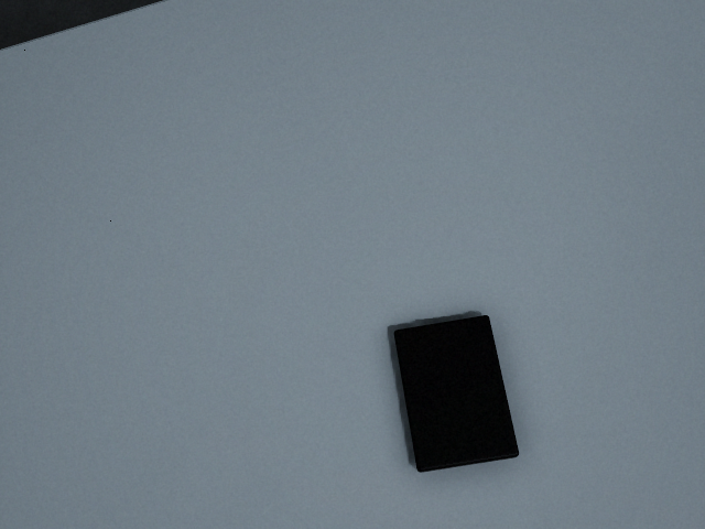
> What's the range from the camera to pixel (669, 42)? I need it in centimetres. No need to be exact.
22 cm
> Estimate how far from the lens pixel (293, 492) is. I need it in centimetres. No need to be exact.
18 cm
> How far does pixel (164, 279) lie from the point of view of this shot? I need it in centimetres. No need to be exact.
20 cm
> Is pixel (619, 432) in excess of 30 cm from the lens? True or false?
false
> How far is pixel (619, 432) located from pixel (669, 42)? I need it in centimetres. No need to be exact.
12 cm
